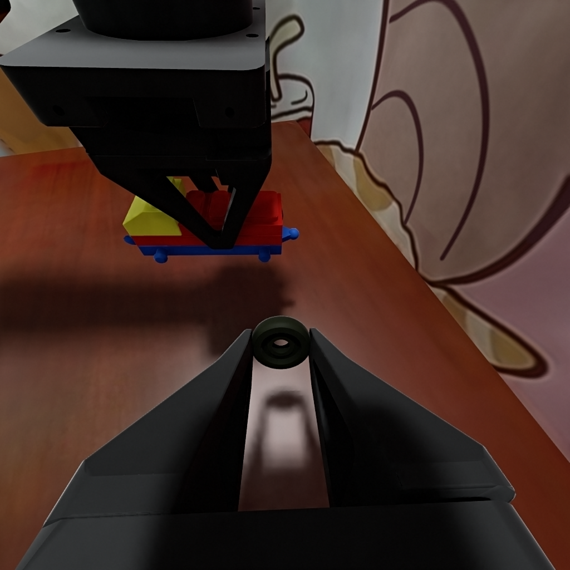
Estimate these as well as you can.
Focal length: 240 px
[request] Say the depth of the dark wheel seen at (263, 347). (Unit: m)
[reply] 0.114
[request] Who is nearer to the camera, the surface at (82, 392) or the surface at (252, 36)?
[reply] surface at (252, 36)
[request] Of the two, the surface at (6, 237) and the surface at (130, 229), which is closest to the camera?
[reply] surface at (130, 229)
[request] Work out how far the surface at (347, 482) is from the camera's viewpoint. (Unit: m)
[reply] 0.080
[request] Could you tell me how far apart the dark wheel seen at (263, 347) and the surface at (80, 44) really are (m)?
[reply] 0.116
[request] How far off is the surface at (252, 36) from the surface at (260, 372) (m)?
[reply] 0.213
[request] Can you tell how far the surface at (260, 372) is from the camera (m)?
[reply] 0.219
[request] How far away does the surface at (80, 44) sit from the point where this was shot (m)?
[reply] 0.067
